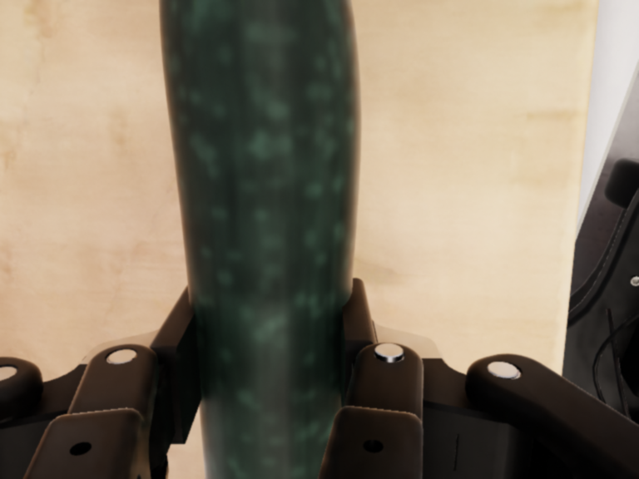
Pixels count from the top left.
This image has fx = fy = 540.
Question: How far does the surface at (89, 446) lie from the point of view of this shot? Use a full sentence.
Answer: From the lens, the surface at (89, 446) is about 67 mm away.

Question: Would the surface at (312, 75) be farther from the viewpoint than the surface at (89, 318)? True or false?
Answer: False.

Question: Is the surface at (506, 386) more in the foreground than the surface at (523, 164)? True or false?
Answer: True.

Question: Is it the surface at (2, 265) or the surface at (292, 412) that's farther from the camera? Use a full sentence.
Answer: Of the two, the surface at (2, 265) and the surface at (292, 412), the farther is the surface at (2, 265).

